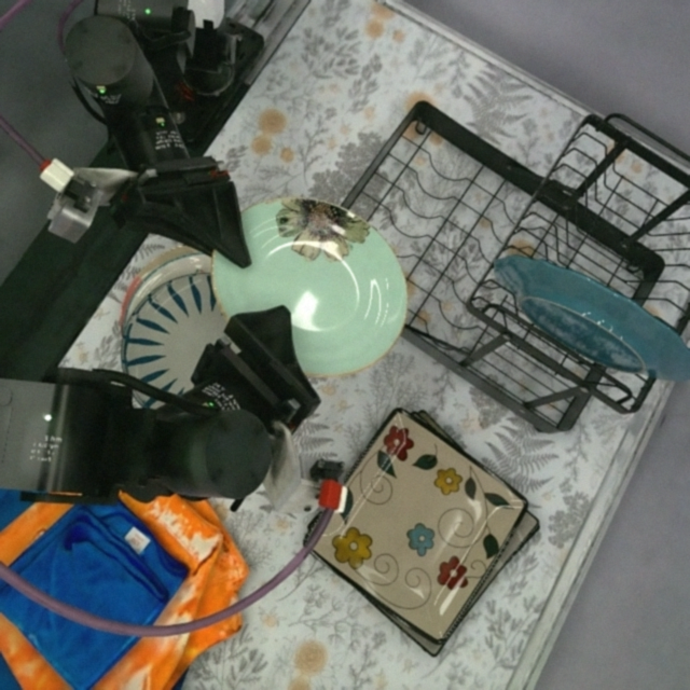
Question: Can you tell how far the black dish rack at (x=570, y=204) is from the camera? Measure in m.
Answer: 0.927 m.

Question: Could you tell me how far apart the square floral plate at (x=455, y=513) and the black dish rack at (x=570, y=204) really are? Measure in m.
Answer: 0.440 m.

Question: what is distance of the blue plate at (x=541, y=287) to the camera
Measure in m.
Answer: 0.618 m.

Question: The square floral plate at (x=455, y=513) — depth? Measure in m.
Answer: 0.867 m.

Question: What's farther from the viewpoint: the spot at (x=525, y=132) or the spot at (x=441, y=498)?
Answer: The spot at (x=525, y=132).

